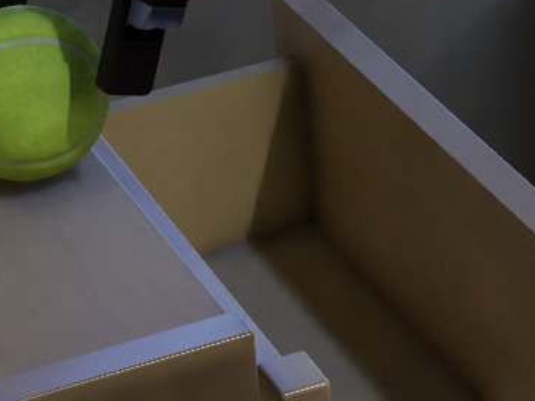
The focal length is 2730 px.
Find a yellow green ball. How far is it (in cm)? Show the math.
Location: (38, 76)
Endpoints: (1, 7), (41, 178)
Size in pixels = √((41 - 1)² + (178 - 7)²) = 176 px
True size ≈ 6.6 cm
Distance = focal length · true size / size in pixels = 2730 · 6.6 / 176 = 102.4 cm
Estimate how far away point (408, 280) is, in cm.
125.1
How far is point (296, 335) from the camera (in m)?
1.262
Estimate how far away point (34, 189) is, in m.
1.042
